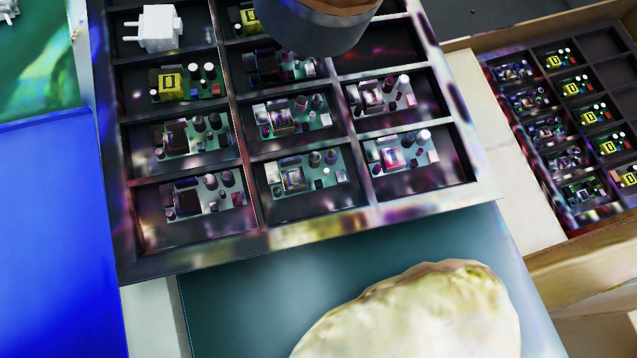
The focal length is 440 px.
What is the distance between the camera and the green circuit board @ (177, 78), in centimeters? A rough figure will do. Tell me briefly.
Roughly 45 cm from the viewpoint.
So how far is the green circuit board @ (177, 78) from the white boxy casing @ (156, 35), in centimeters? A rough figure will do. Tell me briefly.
That's roughly 5 cm.
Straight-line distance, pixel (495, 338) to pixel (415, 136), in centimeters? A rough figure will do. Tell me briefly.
It comes to 20 cm.
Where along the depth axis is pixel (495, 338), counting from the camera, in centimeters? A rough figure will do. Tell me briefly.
Roughly 38 cm from the viewpoint.
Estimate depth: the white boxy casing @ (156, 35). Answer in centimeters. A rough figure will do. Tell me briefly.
Roughly 46 cm from the viewpoint.
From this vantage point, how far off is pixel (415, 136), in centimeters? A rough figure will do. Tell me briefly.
I'd estimate 44 cm.
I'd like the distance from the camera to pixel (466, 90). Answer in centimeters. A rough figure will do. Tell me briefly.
82 cm or so.
